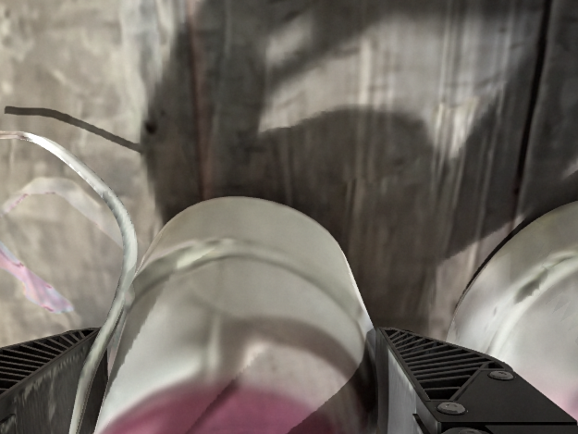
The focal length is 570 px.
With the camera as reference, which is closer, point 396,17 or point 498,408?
point 498,408

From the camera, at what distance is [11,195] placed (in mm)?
194

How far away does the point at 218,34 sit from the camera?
17.5 centimetres

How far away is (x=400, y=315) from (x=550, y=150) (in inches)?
3.03

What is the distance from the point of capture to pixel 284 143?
0.614 feet

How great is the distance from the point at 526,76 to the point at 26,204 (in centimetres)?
16.9

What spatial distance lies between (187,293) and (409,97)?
94 millimetres

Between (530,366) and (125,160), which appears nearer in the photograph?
(530,366)

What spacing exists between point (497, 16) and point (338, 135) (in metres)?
0.06

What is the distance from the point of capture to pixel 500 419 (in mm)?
96

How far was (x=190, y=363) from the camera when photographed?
0.415 ft

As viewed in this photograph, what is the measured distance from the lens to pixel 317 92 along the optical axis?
181 millimetres

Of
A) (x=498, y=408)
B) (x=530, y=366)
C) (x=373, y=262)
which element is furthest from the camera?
(x=373, y=262)

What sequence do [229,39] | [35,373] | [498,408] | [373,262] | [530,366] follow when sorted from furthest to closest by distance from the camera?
1. [373,262]
2. [229,39]
3. [530,366]
4. [35,373]
5. [498,408]

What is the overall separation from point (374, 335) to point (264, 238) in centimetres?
4.3

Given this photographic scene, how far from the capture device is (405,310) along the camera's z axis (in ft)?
0.69

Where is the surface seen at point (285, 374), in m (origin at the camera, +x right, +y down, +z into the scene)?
(-0.001, 0.034, 0.124)

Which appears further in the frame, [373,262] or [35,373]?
[373,262]

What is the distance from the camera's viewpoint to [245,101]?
0.18m

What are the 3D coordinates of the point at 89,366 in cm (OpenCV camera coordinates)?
(-5.1, 3.8, 14.5)

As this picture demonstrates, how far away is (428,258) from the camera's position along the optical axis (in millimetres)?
202

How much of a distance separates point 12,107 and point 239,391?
12.2 cm

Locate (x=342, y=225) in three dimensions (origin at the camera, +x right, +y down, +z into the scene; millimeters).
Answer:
(19, 3, 198)
